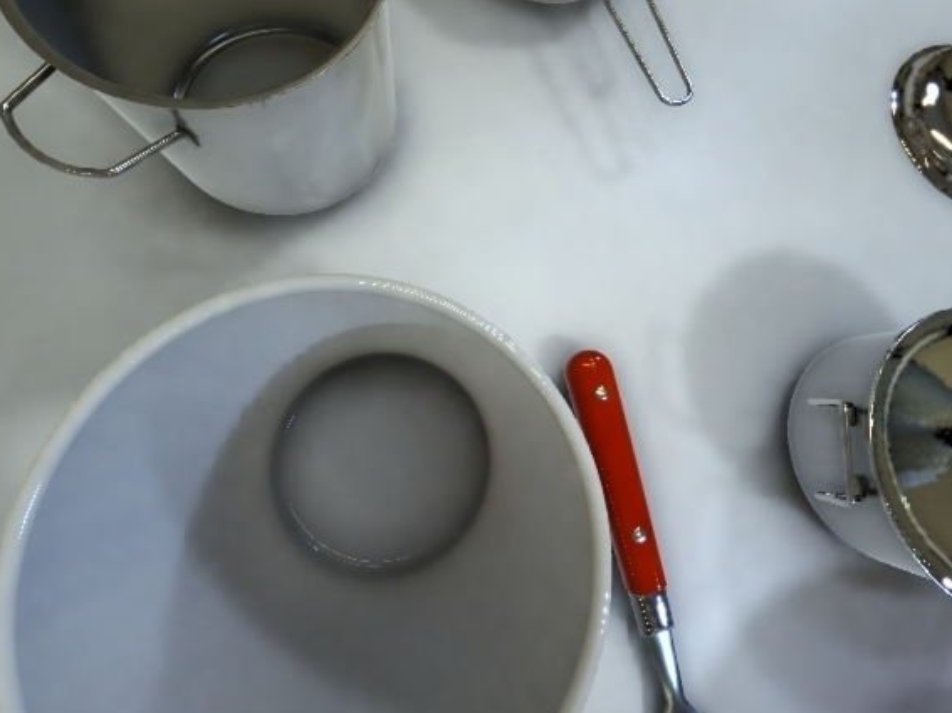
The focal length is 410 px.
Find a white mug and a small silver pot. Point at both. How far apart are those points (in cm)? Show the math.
White mug: pixel (413, 641), depth ≈ 9.7 cm
Small silver pot: pixel (835, 477), depth ≈ 14.6 cm
Difference across the image ≈ 14.5 cm
Depth difference = 14.6 - 9.7 = 4.9 cm
Total distance = √(difference across the image² + depth difference²) = √(14.5² + 4.9²) = 15.3 cm
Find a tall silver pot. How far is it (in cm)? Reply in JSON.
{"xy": [284, 56], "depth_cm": 17.3}
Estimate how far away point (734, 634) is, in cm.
15.3
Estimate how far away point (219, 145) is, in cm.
11.3
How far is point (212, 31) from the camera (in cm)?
16.6
